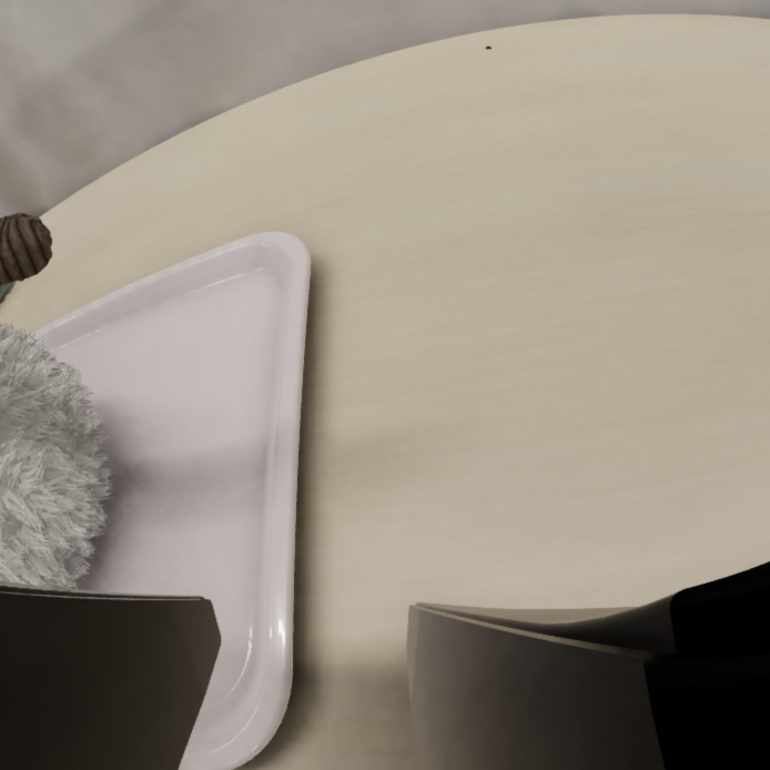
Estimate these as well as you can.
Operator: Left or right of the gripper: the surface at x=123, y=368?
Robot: left
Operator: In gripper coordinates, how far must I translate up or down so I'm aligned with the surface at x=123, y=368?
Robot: up by 1.2 cm
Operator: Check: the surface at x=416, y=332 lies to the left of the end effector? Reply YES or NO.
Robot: NO
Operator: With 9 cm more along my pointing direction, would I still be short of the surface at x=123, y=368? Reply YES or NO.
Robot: YES
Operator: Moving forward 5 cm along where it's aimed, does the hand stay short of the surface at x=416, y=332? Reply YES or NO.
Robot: YES
